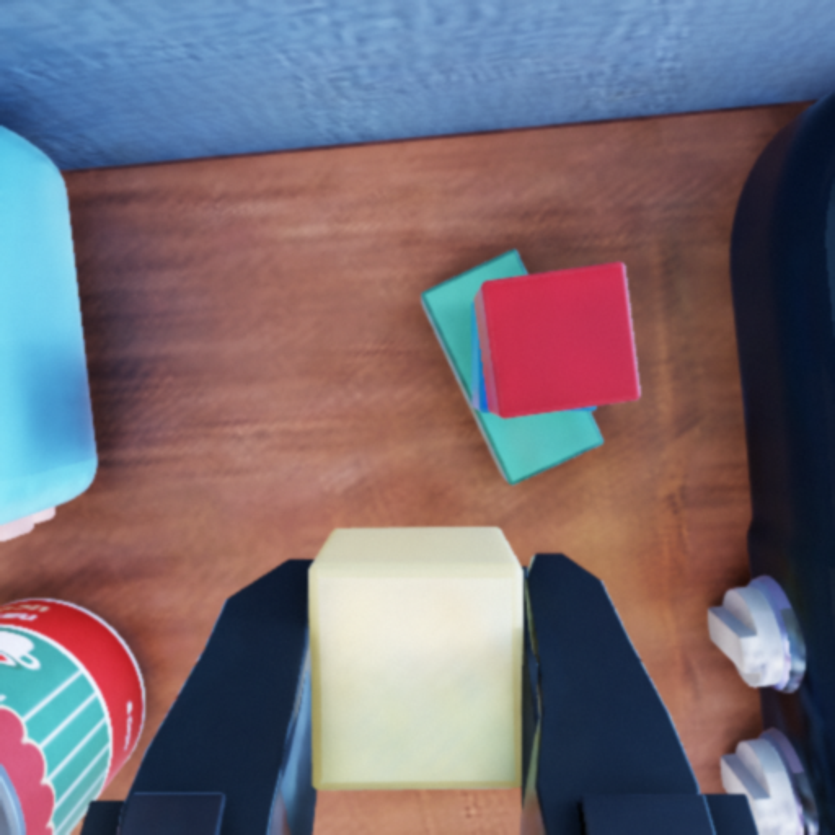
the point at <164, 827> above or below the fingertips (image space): below
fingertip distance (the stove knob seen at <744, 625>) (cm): 15
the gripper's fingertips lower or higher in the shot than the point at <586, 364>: lower
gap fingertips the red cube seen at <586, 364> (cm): 7
